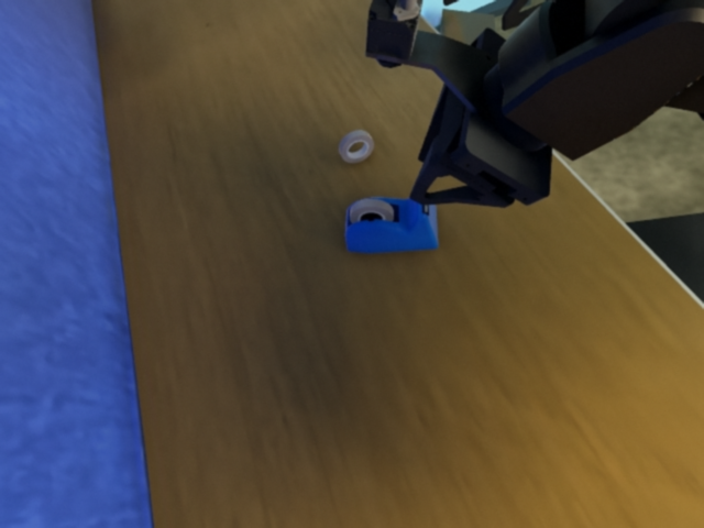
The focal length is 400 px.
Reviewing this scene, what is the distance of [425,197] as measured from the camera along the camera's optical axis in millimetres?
310

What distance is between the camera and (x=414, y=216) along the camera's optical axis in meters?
0.423

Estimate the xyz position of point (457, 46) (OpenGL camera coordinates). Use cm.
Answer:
(6.1, 12.6, -22.9)

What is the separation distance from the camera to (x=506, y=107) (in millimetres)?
202

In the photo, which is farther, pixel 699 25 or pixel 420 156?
pixel 420 156

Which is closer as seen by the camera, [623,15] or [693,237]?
[623,15]

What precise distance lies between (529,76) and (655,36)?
5.0 cm

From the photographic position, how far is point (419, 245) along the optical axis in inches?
17.43

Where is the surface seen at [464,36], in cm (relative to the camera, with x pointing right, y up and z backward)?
(44.3, 89.3, -155.8)

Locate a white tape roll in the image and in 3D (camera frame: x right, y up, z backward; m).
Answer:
(349, 142), at (-0.003, 0.151, -0.494)

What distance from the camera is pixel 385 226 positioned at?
0.428 m

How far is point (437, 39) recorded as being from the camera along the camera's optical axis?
0.736ft

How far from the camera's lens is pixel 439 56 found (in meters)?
0.220

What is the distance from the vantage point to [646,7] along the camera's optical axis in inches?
6.03

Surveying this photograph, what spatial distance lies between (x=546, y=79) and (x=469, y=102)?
4.7 cm

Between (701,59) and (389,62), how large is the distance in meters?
0.140
